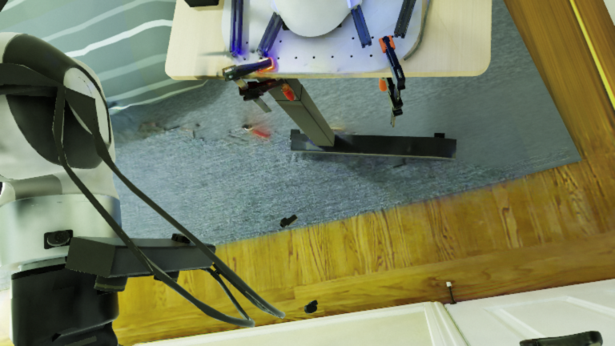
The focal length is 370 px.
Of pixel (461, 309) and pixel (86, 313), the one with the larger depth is pixel (461, 309).
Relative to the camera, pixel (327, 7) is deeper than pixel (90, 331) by 37 cm.
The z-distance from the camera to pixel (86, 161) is 28 cm.
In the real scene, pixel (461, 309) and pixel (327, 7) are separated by 104 cm, point to point.
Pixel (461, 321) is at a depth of 104 cm.
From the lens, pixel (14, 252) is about 27 cm away.
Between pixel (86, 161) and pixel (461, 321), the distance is 106 cm.
